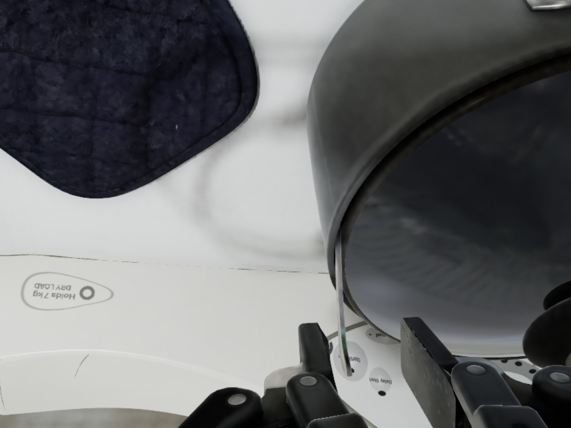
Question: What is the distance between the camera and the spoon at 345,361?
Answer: 6.6 inches

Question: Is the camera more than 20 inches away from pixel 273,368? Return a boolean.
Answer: False

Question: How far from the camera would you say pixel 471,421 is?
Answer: 4.1 inches

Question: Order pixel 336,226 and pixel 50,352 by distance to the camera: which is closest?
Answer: Pixel 336,226

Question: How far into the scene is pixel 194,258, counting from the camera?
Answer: 15.4 inches

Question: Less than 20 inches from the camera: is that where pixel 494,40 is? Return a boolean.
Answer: True

